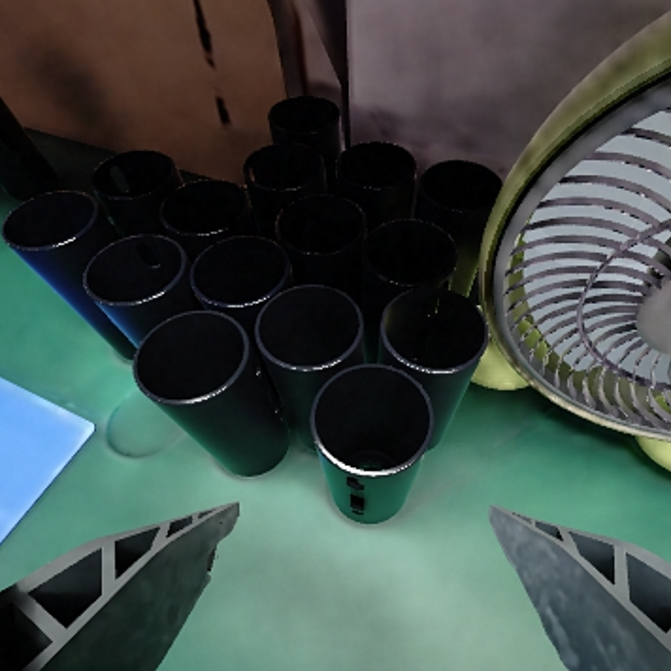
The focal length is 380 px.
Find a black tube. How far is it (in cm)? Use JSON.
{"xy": [385, 432], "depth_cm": 23.0}
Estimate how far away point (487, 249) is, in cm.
19.9
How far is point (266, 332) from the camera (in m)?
0.19
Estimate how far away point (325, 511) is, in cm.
24.7
